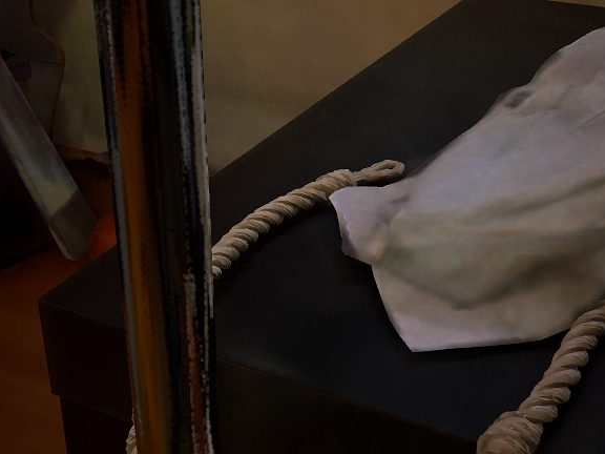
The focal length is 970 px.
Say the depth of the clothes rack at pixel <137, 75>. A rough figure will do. 21 centimetres.
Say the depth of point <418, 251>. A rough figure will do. 41 centimetres.
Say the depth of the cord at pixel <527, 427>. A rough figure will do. 31 centimetres.
